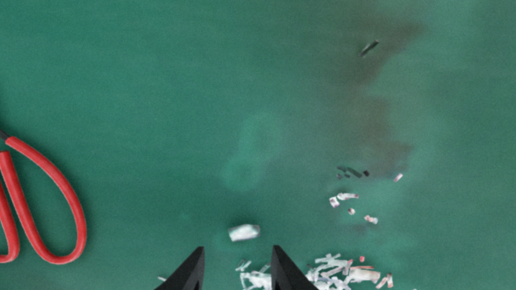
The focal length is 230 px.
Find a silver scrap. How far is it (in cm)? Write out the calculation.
Position in the image: (243, 229)
Endpoints: (228, 234), (259, 230)
Size in the image = sqrt((259 - 228)^2 + (234 - 230)^2) = 31 px
True size: about 1.8 cm
Depth = focal length * true size / size in the image = 230 * 1.8 / 31 = 13.4 cm
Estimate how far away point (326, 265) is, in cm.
14.0
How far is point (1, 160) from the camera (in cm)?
11.6
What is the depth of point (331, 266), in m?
0.140
